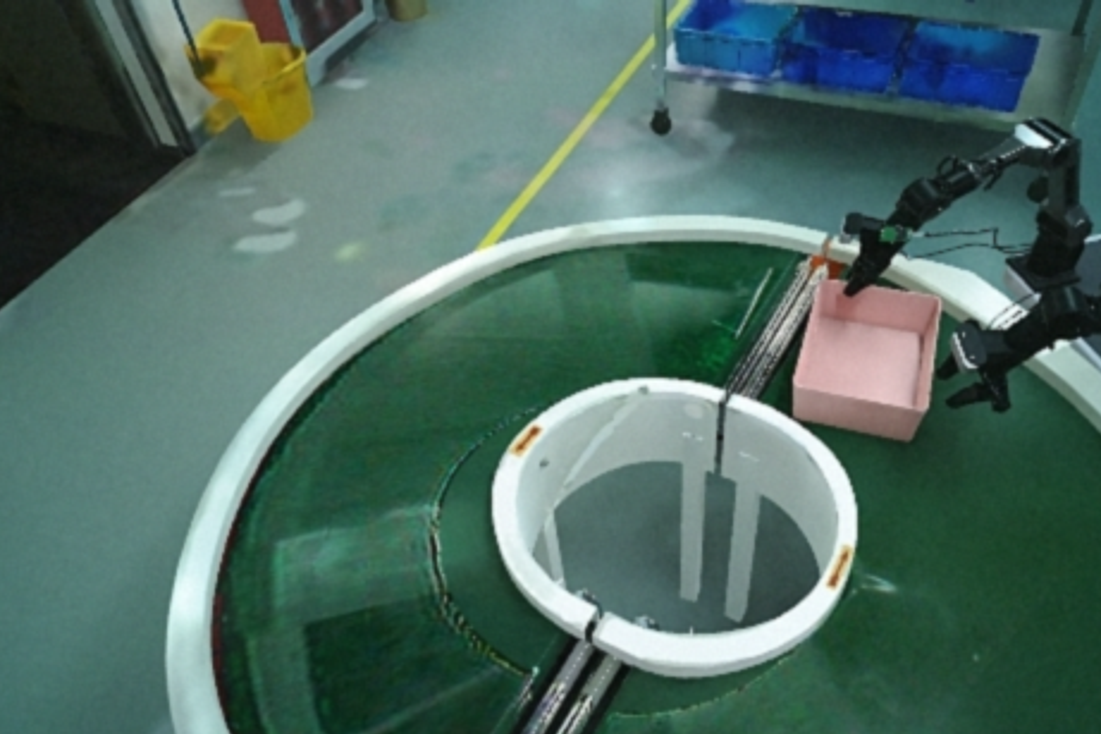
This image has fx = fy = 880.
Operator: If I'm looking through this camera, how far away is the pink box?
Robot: 1.70 m
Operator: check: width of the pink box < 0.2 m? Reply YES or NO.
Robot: NO
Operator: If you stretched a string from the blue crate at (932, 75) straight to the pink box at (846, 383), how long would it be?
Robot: 1.90 m
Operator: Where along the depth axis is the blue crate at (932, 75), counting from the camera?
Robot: 3.07 m
